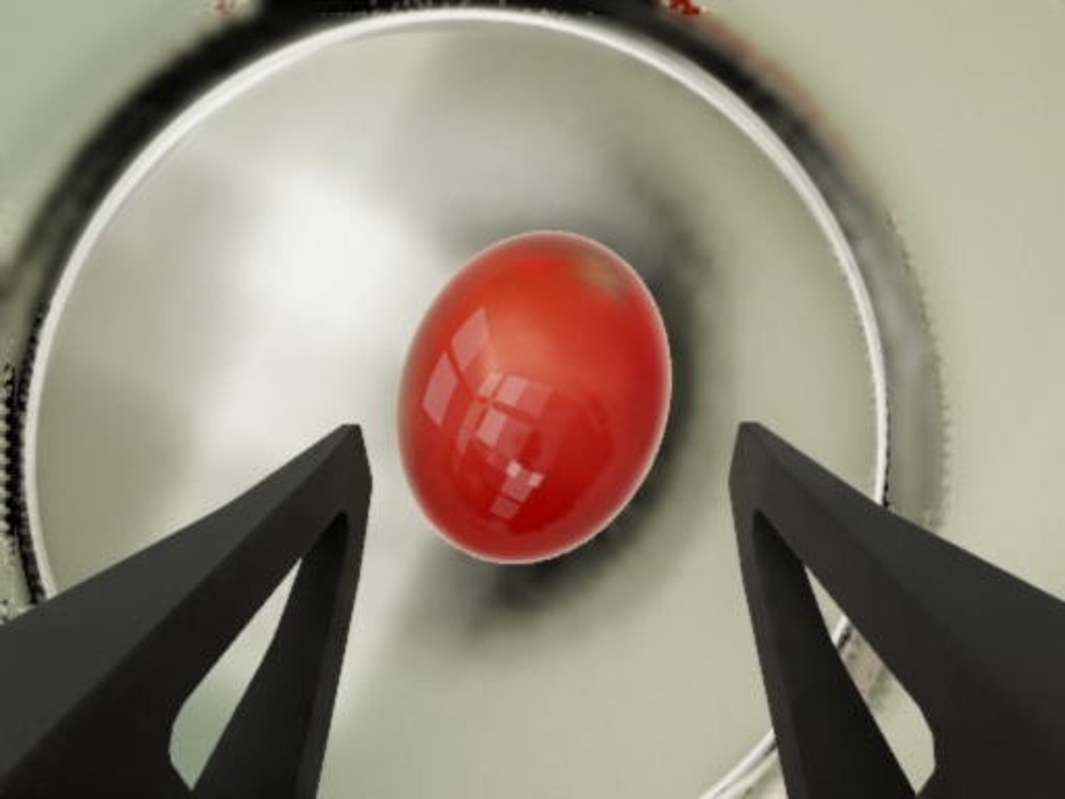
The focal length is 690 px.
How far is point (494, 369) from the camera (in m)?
0.13
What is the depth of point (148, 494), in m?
0.17
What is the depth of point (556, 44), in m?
0.16
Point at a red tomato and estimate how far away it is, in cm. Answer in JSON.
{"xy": [504, 396], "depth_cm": 12.9}
